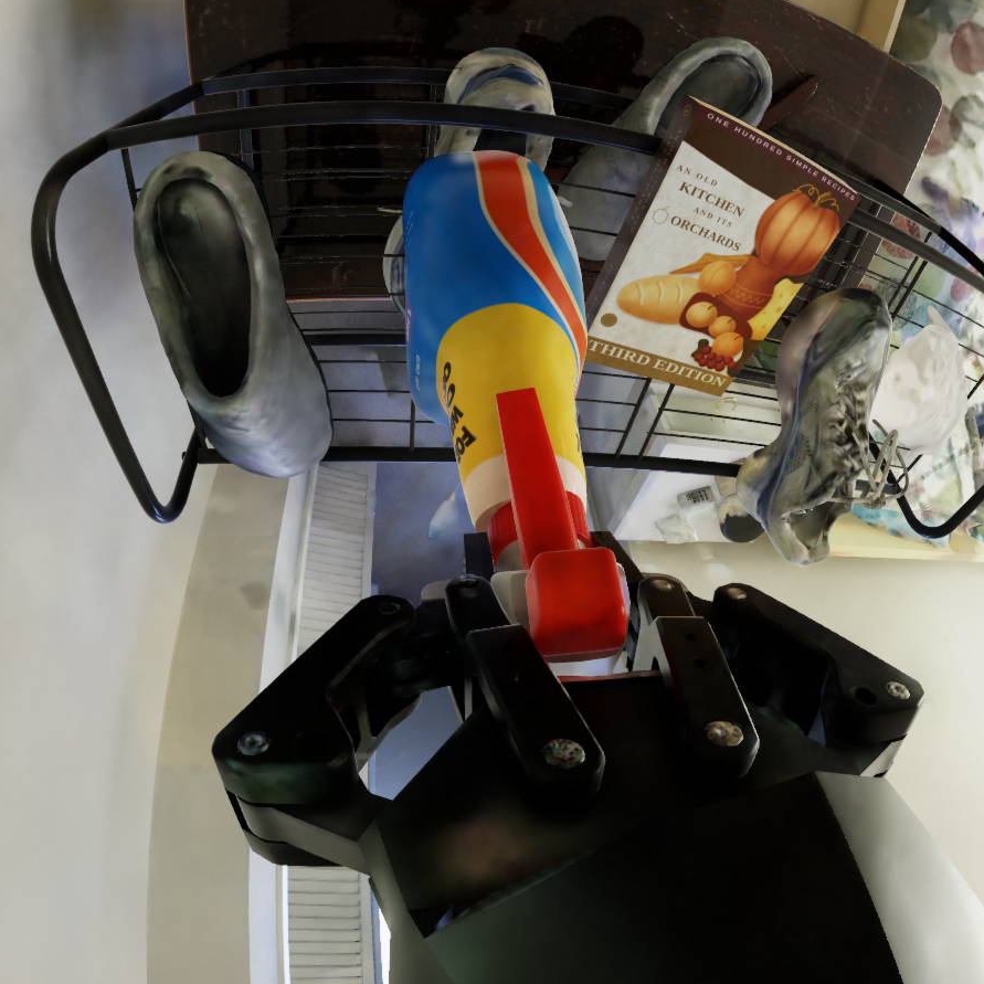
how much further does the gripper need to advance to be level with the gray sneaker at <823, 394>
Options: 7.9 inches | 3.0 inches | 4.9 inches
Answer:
7.9 inches
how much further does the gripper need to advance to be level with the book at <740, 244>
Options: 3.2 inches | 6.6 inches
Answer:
6.6 inches
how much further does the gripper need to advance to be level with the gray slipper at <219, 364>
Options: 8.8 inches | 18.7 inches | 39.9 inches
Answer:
8.8 inches
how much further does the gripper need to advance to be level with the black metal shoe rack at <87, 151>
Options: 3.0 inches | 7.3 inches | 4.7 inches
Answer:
4.7 inches
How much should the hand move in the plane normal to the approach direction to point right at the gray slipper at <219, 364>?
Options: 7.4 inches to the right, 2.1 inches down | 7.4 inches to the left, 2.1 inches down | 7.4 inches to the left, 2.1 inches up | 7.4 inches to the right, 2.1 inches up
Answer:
7.4 inches to the left, 2.1 inches up
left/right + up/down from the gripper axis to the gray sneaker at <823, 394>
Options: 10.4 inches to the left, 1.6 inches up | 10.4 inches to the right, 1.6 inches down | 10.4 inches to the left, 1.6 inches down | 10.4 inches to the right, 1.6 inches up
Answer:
10.4 inches to the right, 1.6 inches up
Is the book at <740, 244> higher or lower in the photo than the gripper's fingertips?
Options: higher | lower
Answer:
higher
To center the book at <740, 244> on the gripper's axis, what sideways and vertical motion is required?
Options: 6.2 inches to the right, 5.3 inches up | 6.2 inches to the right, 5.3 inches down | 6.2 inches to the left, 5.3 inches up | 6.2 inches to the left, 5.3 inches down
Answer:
6.2 inches to the right, 5.3 inches up
